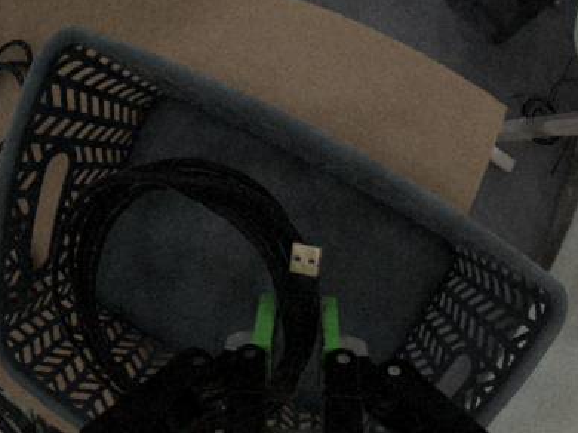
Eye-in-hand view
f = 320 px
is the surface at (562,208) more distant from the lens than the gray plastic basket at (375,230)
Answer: Yes
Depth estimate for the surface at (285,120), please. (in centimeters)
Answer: Approximately 10.9 centimeters
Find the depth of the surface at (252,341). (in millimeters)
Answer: Approximately 117 millimeters
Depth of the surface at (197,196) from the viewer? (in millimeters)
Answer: Approximately 133 millimeters
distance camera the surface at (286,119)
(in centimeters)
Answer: Approximately 10.8 centimeters
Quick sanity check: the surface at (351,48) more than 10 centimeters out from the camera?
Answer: Yes
